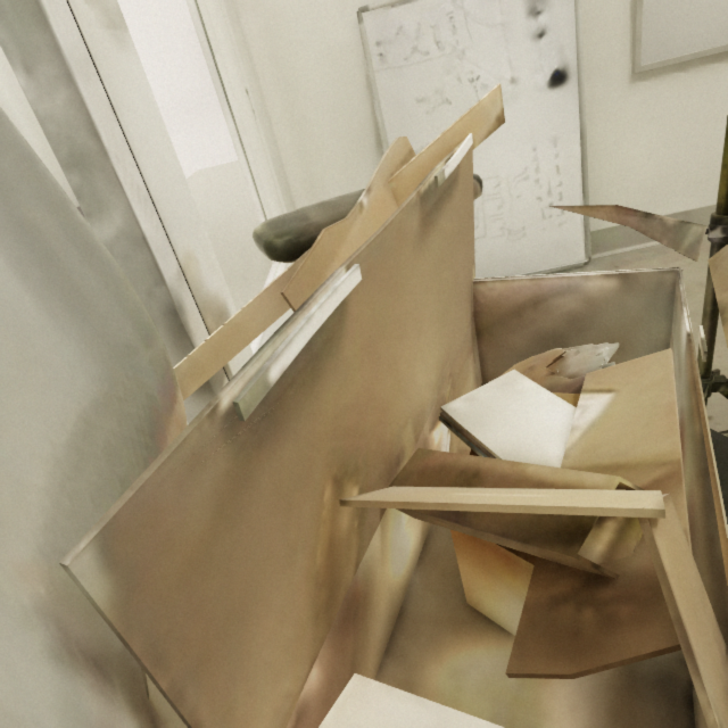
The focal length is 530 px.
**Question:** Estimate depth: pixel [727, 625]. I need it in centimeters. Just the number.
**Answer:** 21.0

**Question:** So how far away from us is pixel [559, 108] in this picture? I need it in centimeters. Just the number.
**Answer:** 158.8

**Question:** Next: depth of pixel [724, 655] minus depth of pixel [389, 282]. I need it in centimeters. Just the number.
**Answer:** -11.1

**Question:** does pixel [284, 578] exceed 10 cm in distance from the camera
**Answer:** yes

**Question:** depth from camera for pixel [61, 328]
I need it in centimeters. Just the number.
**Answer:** 30.7

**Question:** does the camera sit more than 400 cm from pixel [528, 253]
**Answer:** no

